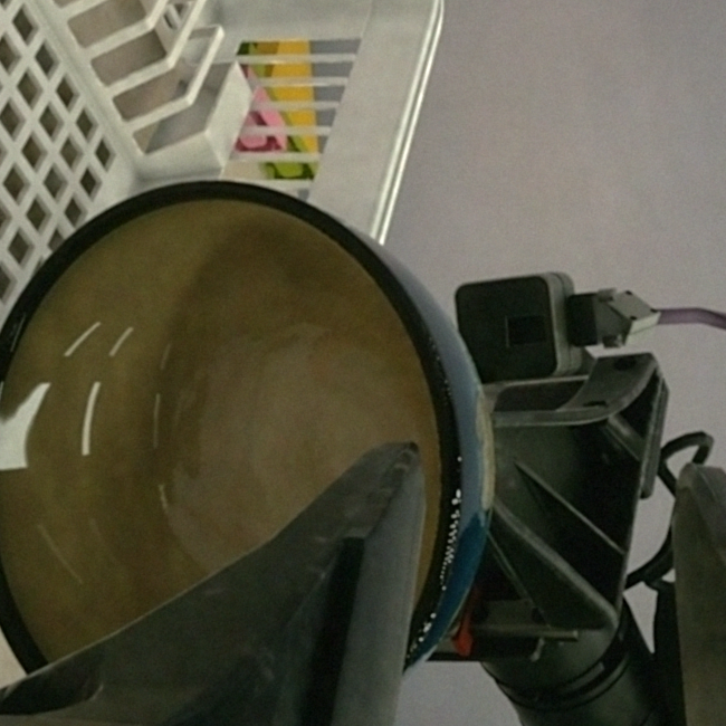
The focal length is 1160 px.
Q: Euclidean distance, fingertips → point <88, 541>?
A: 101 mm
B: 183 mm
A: B
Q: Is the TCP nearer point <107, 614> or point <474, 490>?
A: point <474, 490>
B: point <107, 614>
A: A
